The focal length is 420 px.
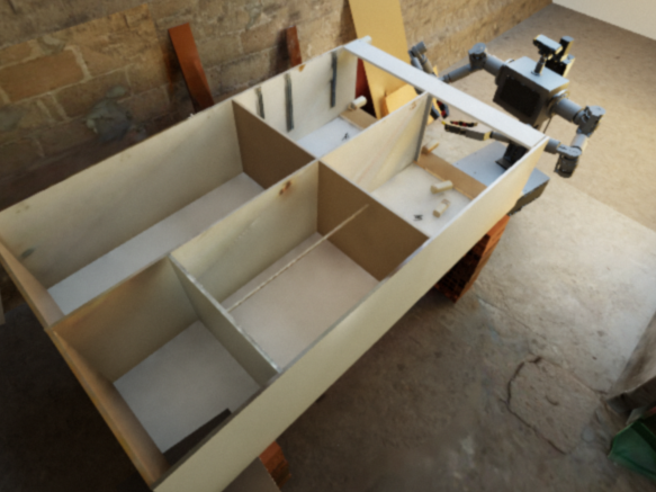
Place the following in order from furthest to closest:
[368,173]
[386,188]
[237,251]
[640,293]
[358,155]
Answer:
[640,293] > [386,188] > [368,173] > [358,155] > [237,251]

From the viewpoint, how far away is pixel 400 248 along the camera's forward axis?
1.809 metres

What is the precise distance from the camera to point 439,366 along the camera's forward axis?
2573 mm

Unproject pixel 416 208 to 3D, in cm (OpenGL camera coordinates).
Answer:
(50.4, 21.0, -239.0)

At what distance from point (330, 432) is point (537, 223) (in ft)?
7.534

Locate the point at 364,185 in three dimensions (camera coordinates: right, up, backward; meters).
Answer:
(0.200, 0.336, -2.345)

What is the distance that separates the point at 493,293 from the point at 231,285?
1868 mm

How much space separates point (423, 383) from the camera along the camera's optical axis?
8.228 feet

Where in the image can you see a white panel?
[487,114]

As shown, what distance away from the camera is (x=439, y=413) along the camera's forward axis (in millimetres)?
2395

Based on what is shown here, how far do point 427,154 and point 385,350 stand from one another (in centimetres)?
125.5

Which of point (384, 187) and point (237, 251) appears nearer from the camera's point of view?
point (237, 251)

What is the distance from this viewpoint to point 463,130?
2.409m

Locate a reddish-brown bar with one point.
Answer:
(295,44)

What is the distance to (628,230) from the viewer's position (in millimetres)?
3315

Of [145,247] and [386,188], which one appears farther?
[386,188]

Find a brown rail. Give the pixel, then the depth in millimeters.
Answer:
(457, 180), 2506 millimeters

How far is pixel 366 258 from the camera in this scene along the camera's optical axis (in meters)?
2.058

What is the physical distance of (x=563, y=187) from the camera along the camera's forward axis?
3.597 meters

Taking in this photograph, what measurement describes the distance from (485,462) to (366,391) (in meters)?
0.731
